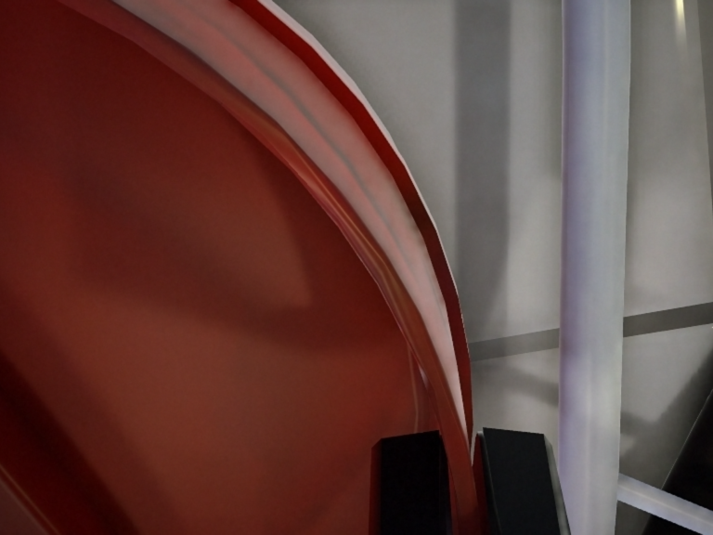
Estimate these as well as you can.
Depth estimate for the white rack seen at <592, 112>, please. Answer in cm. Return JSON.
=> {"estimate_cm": 11.8}
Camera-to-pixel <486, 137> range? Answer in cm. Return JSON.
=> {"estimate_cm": 15.2}
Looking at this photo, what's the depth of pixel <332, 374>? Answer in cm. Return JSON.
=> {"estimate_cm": 12.7}
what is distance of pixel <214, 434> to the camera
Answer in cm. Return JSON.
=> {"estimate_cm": 13.1}
